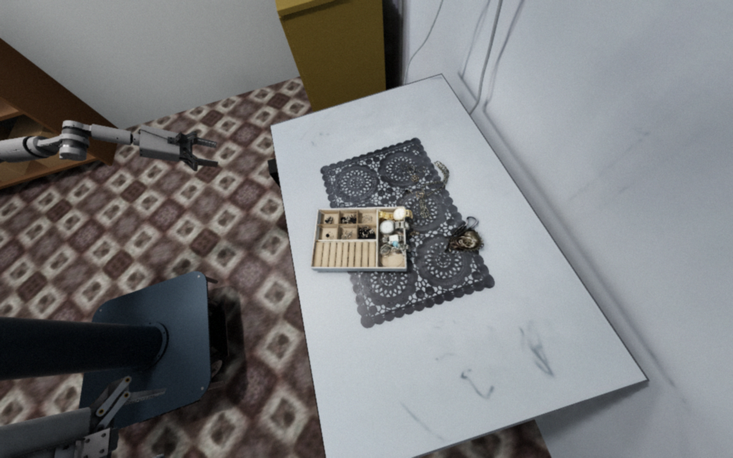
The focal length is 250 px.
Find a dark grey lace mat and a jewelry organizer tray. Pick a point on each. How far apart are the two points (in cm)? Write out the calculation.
Dark grey lace mat: pixel (426, 245), depth ≈ 59.2 cm
Jewelry organizer tray: pixel (336, 248), depth ≈ 59.7 cm
Gap in the image plane ≈ 21.3 cm
Depth gap = 59.7 − 59.2 = 0.5 cm
Straight-line distance = √(gap in the image plane² + depth gap²) = √(21.3² + 0.5²) = 21.3 cm
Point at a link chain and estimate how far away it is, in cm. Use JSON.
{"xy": [424, 217], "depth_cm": 62.0}
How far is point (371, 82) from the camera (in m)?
1.41
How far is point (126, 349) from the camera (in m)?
0.89
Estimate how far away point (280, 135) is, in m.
0.80
